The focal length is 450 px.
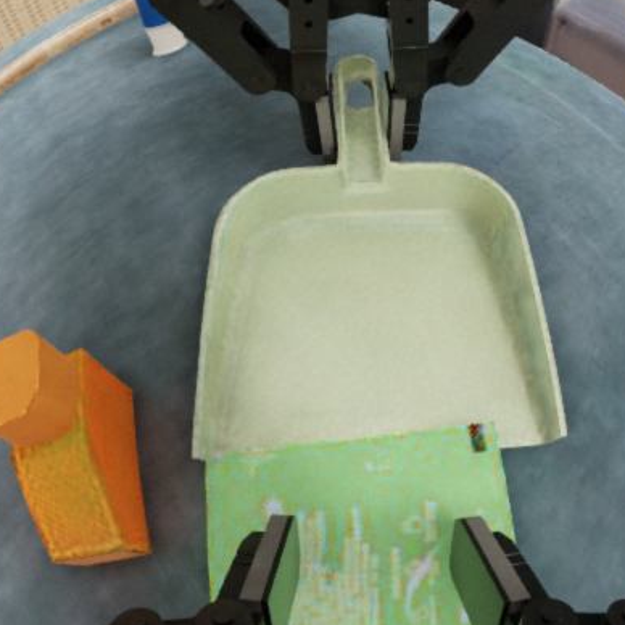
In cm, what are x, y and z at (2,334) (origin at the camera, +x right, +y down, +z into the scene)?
(-16.1, 0.3, 19.4)

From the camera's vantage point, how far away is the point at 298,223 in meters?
0.19

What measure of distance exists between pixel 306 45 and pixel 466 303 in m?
0.11

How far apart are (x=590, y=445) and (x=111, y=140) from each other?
31.6 centimetres

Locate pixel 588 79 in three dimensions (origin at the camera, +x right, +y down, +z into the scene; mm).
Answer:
(197, -189, 262)

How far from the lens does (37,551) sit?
0.13m

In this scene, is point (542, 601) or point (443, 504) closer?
point (542, 601)

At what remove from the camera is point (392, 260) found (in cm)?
17.7

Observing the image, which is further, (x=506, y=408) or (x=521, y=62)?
(x=521, y=62)

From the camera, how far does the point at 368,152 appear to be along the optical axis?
18.4 centimetres

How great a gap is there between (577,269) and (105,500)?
0.657ft

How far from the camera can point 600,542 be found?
0.365ft

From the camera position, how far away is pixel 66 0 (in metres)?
0.83

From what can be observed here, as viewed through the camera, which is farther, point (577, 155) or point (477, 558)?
point (577, 155)

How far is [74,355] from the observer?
0.13 meters

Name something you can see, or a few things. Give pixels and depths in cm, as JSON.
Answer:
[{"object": "light green dustpan", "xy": [298, 263], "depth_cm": 18.1}, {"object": "orange block", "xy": [94, 471], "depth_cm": 11.7}, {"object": "light brown rod", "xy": [42, 50], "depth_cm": 40.0}]

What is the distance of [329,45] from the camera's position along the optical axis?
302 mm

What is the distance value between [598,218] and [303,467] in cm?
18.0
